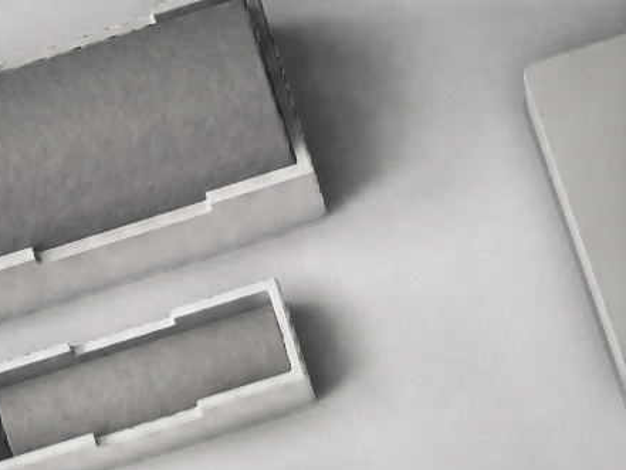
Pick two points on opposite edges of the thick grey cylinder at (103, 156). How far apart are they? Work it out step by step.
Physical span ≈ 3.1 cm
Edges: (70, 51), (125, 225)
Span in the image = sqrt((125 - 70)^2 + (225 - 51)^2) = 182 px
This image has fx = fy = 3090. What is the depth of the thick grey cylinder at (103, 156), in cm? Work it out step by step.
Distance from the camera = focal length * physical span / span in the image = 3090 * 3.1 / 182 = 52.6 cm
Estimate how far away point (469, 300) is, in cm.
52.1
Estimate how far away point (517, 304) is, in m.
0.52
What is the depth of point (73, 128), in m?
0.51
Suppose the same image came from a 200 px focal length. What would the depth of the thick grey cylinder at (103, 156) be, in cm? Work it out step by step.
Distance from the camera = focal length * physical span / span in the image = 200 * 3.1 / 182 = 3.4 cm
